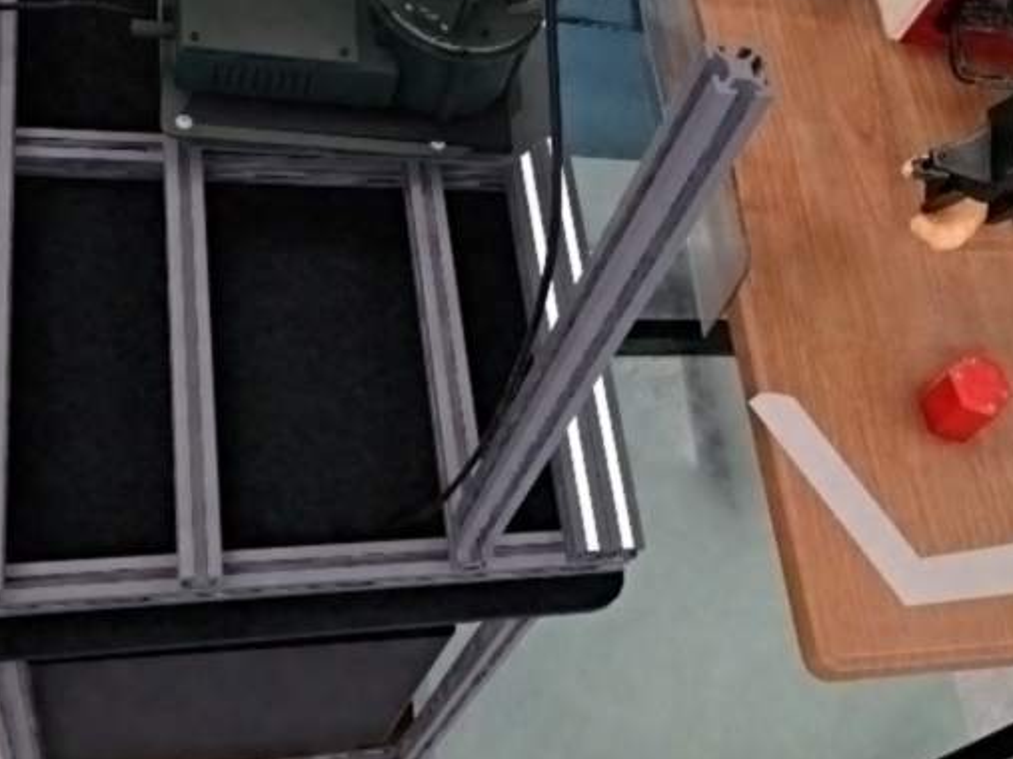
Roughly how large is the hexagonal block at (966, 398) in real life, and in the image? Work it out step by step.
True size ≈ 5.7 cm
Edge pixels: (932, 433), (999, 365)
Size in pixels = sqrt((999 - 932)^2 + (433 - 365)^2) = 95 px
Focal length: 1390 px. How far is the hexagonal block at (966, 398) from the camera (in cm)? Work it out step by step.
Depth = focal length * true size / size in pixels = 1390 * 5.7 / 95 = 83.4 cm
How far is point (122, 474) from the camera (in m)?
0.717
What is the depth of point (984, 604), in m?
0.801
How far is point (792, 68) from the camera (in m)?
0.963
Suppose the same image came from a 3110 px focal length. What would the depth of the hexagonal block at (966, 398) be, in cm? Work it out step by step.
Depth = focal length * true size / size in pixels = 3110 * 5.7 / 95 = 186.6 cm
